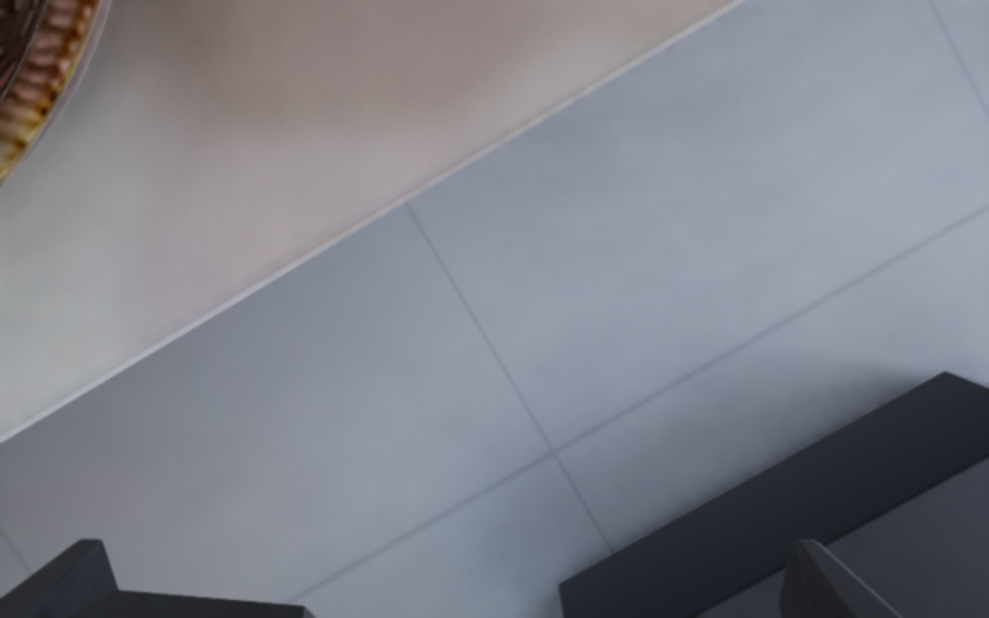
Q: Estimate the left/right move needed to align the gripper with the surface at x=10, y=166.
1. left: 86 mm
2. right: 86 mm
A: 1.
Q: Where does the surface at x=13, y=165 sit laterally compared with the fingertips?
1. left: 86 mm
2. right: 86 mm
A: 1.
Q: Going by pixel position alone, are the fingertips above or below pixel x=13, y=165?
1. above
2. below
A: 2.
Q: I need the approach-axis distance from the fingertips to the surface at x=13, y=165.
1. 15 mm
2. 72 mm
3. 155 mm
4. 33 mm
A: 2.
